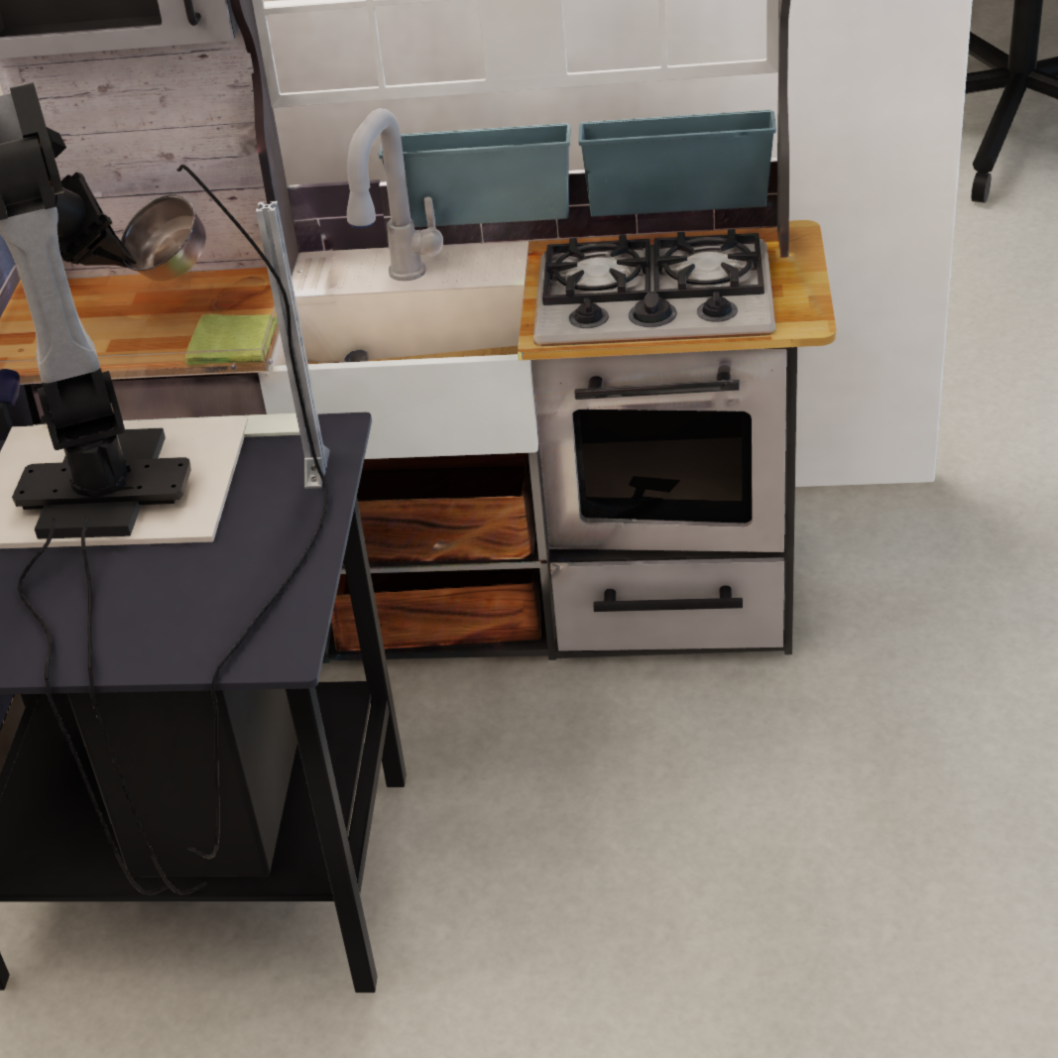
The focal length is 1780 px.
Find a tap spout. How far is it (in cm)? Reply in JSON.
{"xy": [368, 131], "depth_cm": 216.7}
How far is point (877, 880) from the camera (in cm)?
216.5
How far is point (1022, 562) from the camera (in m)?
2.579
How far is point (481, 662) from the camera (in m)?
2.551
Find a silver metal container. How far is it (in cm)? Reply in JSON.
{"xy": [160, 250], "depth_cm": 232.6}
